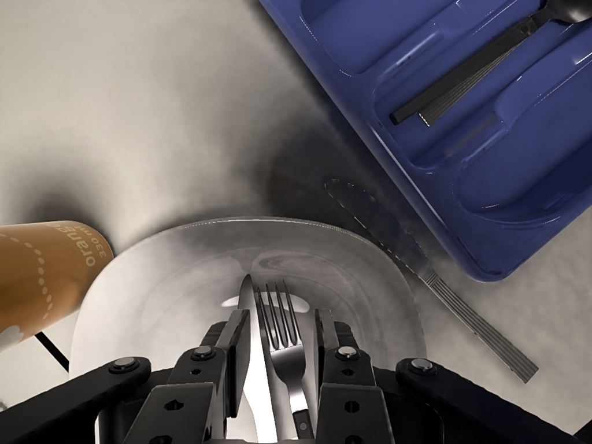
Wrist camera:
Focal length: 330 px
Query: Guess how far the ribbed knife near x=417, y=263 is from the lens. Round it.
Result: 24 cm
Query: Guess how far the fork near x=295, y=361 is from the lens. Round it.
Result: 23 cm
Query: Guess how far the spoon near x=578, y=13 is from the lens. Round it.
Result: 23 cm
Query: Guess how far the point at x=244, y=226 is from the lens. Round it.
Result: 19 cm
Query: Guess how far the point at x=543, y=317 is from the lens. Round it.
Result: 25 cm
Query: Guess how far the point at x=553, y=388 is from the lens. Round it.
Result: 25 cm
